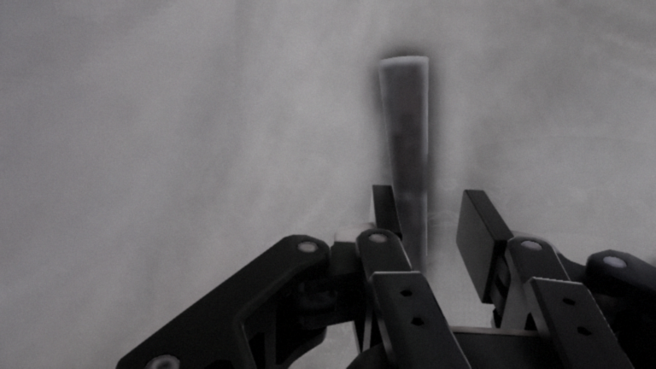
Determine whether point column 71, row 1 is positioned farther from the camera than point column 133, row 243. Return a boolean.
false
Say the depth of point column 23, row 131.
approximately 9.7cm
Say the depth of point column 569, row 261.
approximately 13.0cm
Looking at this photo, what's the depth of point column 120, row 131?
approximately 12.5cm
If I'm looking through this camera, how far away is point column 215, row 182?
approximately 18.1cm
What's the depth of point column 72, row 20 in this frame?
approximately 9.3cm
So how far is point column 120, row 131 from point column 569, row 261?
approximately 12.3cm
